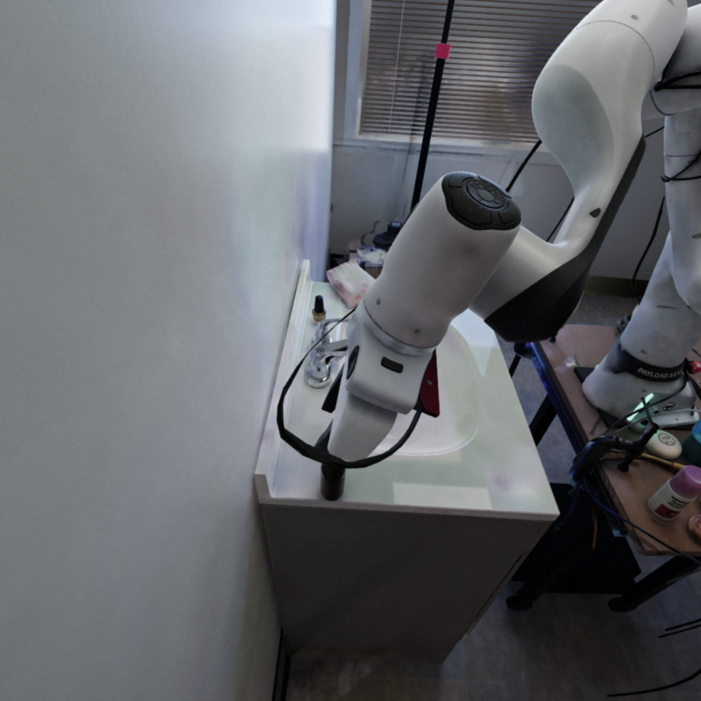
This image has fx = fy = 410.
Can you tell how far the brown dropper bottle at 328,476 is from the camera (inches)? Format: JSON -> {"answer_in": 23.1}
From this vantage point, how far off is the flat panel at 510,574 (inches)? Format: JSON -> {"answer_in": 31.3}
Is the spot at 25,365 or the white bottle at 662,498 the nearer one? Format: JSON -> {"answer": "spot at 25,365"}
How much is the distance from the flat panel at 510,574 to the white bottle at 662,498 (inches)? Format: JSON -> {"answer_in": 11.9}
Which is farther away in this picture, the spot at 277,555 or the spot at 160,288? Format: JSON -> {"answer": "spot at 277,555"}
What's the z-distance of the spot at 681,110 from the camera (inches)? Format: JSON -> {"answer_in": 20.5}
